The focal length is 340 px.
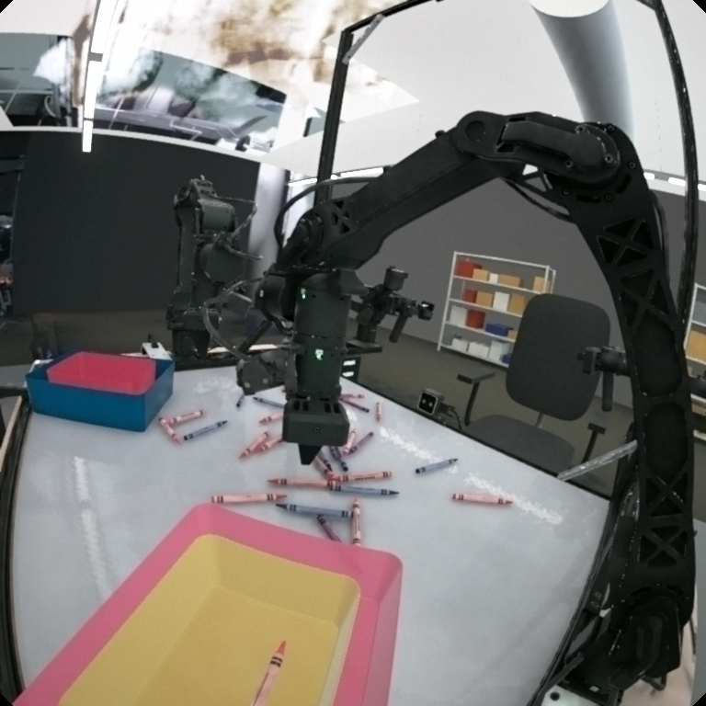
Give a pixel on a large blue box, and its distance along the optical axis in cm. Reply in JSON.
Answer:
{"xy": [117, 414], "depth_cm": 43.3}

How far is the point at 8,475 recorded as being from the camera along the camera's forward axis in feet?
0.77

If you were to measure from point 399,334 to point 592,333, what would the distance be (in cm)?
95.0

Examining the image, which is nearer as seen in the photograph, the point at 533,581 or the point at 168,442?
the point at 533,581

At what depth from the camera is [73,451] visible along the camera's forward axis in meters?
0.35

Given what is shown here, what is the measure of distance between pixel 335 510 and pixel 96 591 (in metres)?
0.28

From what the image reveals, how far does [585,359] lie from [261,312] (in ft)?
2.27

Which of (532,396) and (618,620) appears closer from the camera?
(618,620)

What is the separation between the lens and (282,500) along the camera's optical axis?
382 mm

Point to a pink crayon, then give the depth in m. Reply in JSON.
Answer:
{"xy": [274, 668], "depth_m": 0.159}

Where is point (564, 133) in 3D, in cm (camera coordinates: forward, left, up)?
(12.5, -11.0, 11.4)

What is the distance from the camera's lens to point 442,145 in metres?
0.21

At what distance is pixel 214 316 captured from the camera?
19.33 inches

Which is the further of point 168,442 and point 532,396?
point 532,396

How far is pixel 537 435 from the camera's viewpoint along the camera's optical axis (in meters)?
1.35

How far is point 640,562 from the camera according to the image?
0.377 feet

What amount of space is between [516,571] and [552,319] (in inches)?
55.07

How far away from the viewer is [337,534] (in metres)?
0.34

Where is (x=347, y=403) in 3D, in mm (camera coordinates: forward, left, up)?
(710, 11, -106)
